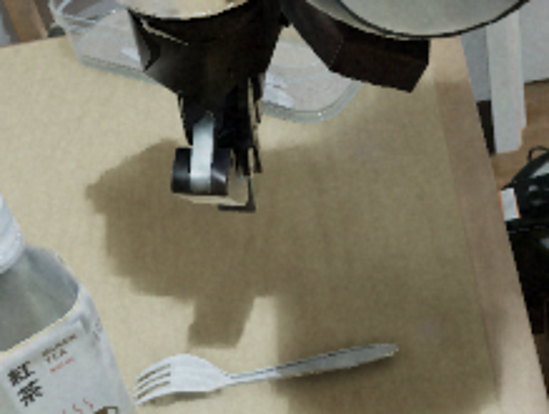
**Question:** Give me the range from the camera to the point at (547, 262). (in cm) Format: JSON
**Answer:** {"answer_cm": 139.1}

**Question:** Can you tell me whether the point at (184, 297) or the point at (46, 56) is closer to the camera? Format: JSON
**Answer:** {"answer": "point at (184, 297)"}

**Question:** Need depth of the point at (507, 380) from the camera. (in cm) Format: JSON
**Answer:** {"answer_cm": 63.3}

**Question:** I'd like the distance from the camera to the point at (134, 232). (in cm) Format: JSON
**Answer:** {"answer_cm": 76.4}

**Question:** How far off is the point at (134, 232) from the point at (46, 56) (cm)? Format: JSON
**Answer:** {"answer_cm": 23.4}

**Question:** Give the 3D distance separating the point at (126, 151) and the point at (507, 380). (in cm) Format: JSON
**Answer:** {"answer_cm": 32.0}

